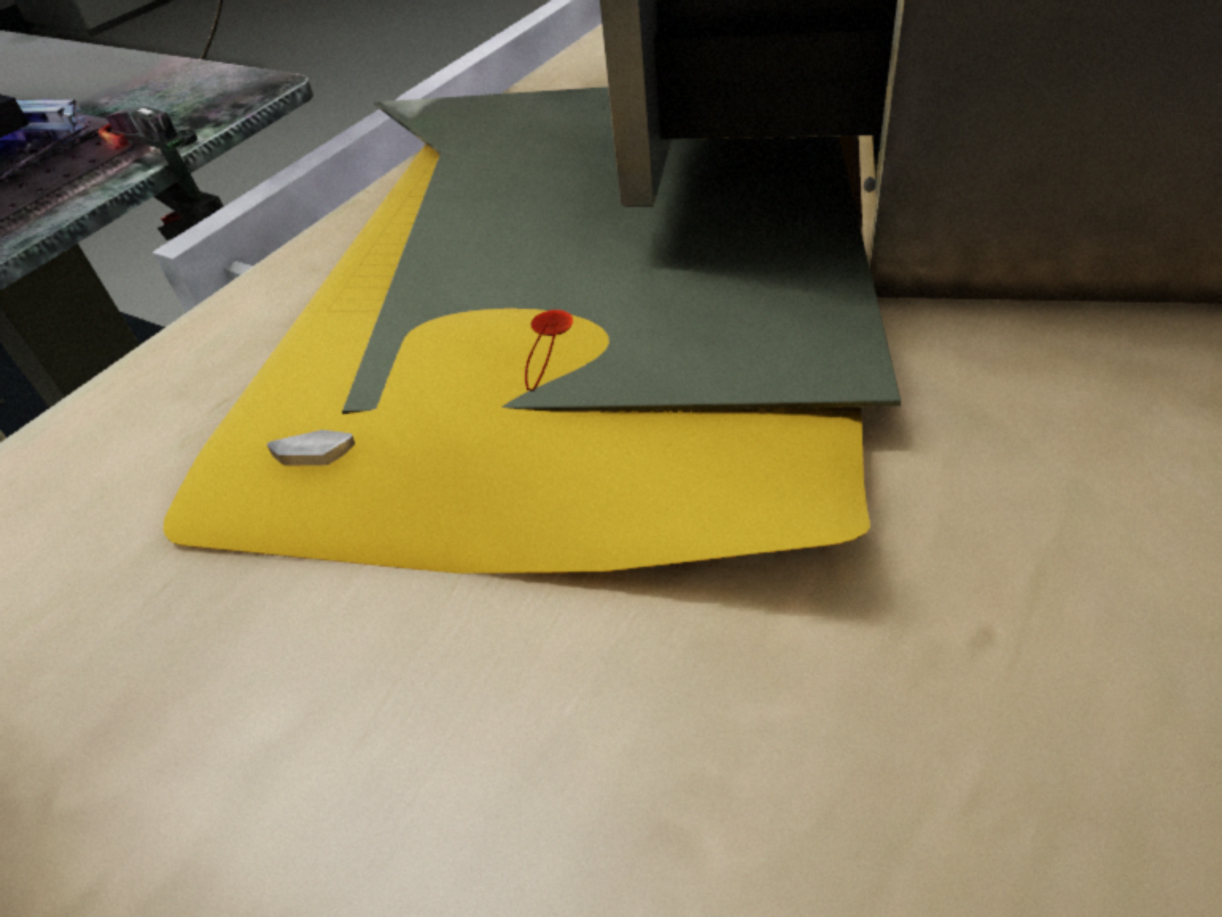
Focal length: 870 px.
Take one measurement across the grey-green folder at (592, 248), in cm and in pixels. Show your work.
Actual size: about 20.6 cm
Edge pixels: (402, 252), (863, 244)
Size in the image = sqrt((863 - 402)^2 + (252 - 244)^2) = 461 px
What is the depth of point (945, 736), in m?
0.232
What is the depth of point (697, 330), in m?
0.335
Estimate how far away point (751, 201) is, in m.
0.404
